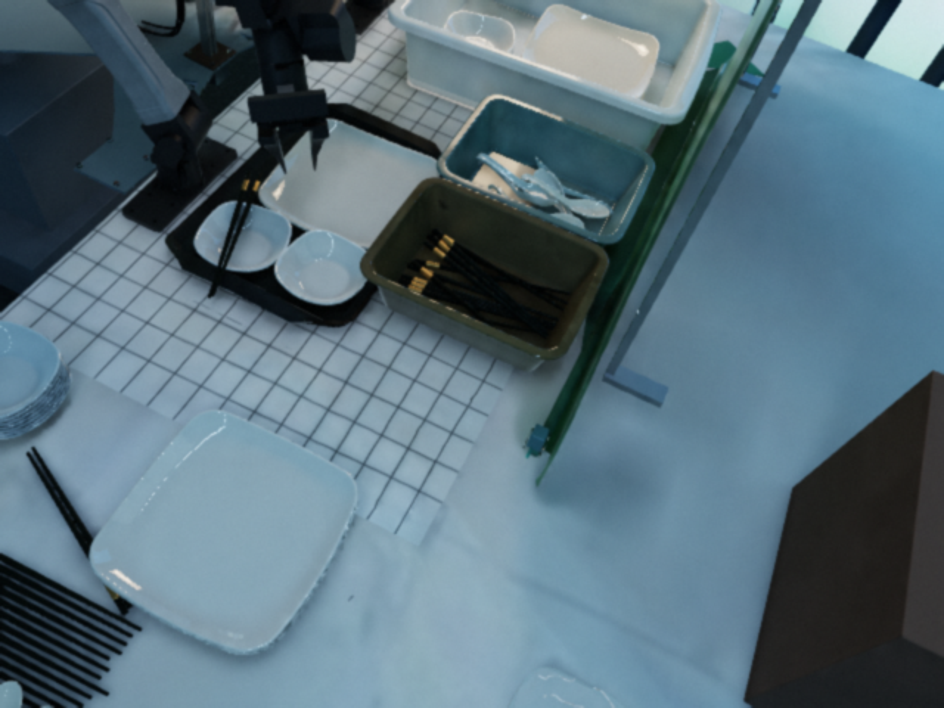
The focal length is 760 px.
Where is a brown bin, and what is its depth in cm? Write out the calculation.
Position in the image: (421, 211)
Edges: (385, 226), (584, 319)
Apparent size = √((584 - 385)² + (319 - 226)²) = 220 px
Real size ≈ 30.6 cm
Depth = focal length · real size / apparent size = 760 · 30.6 / 220 = 105.7 cm
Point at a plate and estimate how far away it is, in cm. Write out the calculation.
Position in the image: (247, 506)
Edges: (168, 623), (280, 436)
Apparent size = √((280 - 168)² + (623 - 436)²) = 218 px
Real size ≈ 24.0 cm
Depth = focal length · real size / apparent size = 760 · 24.0 / 218 = 83.7 cm
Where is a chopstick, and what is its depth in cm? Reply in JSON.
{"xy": [46, 661], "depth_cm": 78.6}
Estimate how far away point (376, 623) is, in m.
0.86
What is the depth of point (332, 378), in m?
1.03
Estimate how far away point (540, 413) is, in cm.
104.4
